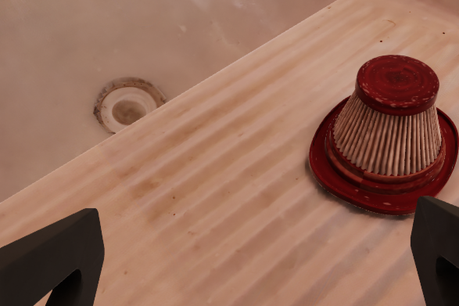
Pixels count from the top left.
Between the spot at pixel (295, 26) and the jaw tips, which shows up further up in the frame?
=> In the frame, the spot at pixel (295, 26) appears further up.
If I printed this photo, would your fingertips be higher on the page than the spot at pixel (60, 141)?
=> No.
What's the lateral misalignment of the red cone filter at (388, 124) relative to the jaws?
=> Roughly 7.9 centimetres right for the red cone filter at (388, 124).
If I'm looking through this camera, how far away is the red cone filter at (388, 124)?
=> About 26.9 centimetres.
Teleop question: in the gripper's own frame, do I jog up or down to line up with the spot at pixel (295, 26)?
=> In the tool frame, pointing straight at the spot at pixel (295, 26) requires the gripper to move down.
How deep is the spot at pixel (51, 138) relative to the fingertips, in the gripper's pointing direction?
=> 33.1 centimetres from the fingertips.
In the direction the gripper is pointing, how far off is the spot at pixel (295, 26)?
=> The spot at pixel (295, 26) is 34.4 centimetres ahead.
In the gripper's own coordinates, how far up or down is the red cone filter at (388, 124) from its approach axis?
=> For the arm to point straight at the red cone filter at (388, 124), its up/down shift in the gripper's own frame is 4.5 centimetres down.
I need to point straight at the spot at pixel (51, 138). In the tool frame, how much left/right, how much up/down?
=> Aligning the claw with the spot at pixel (51, 138) in the gripper frame takes 20.5 centimetres left and 14.3 centimetres down.
